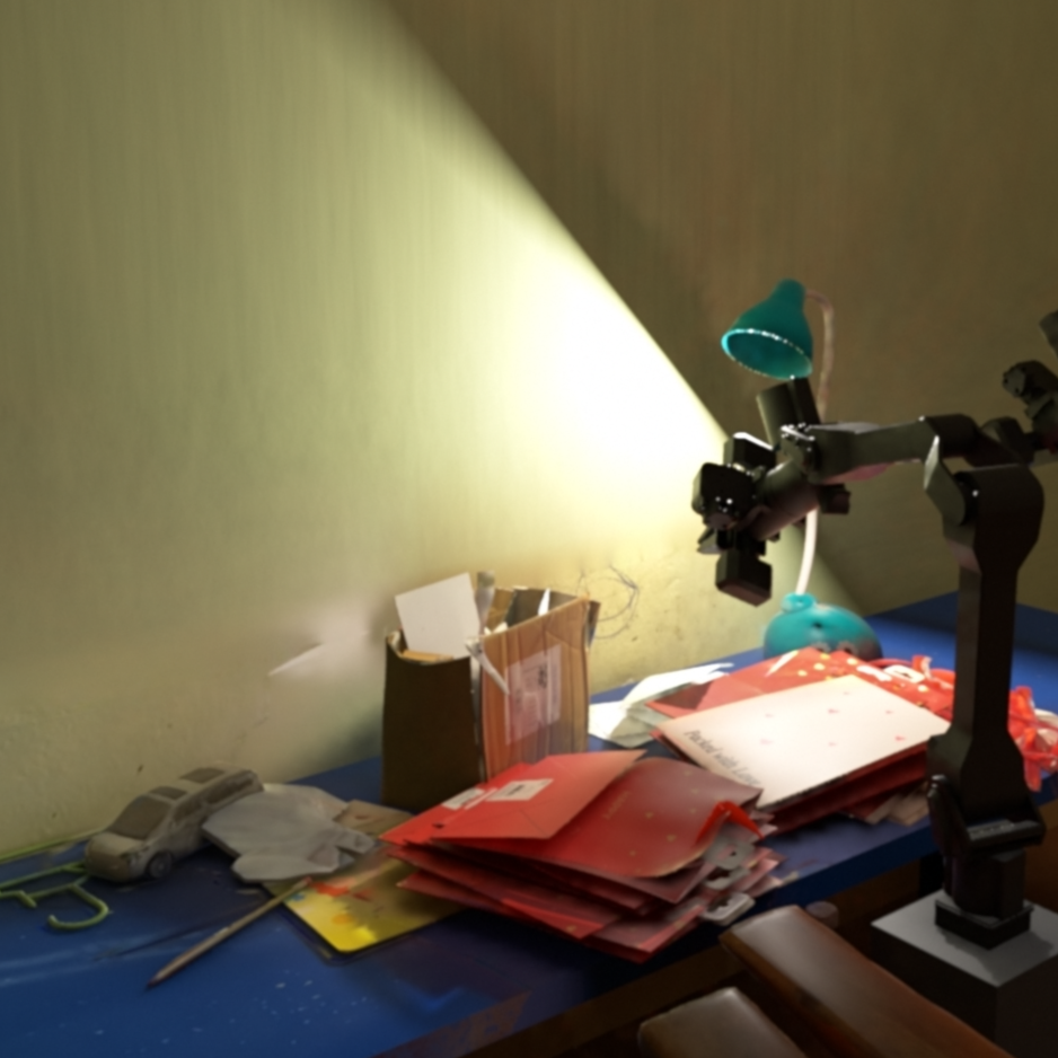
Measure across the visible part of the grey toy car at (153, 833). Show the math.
Actual span ≈ 17.6 cm
Edge pixels: (95, 875), (247, 768)
Span in pixels = √((247 - 95)² + (875 - 768)²) = 186 px
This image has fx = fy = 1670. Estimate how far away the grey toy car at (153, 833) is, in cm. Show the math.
Distance = focal length × actual span / span in pixels = 1670 × 17.6 / 186 = 158.0 cm
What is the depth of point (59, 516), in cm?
156.9
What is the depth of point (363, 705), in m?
1.827
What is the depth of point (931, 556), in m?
2.441
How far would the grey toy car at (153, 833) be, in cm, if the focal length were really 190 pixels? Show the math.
Distance = focal length × actual span / span in pixels = 190 × 17.6 / 186 = 18.0 cm
